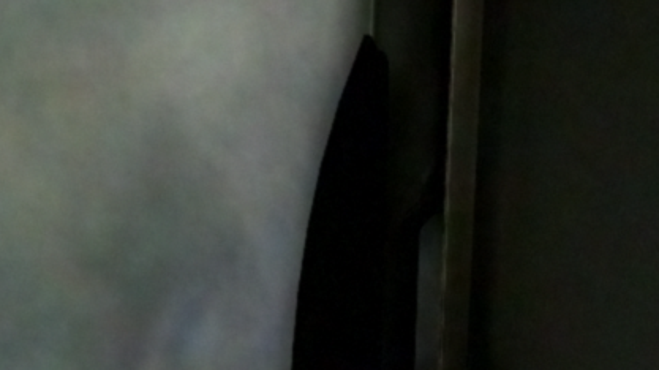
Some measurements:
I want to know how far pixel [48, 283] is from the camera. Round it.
13 cm or so.

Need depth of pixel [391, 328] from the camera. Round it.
16 cm.

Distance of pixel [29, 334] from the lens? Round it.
It's 13 cm away.

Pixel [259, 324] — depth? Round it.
15 cm.

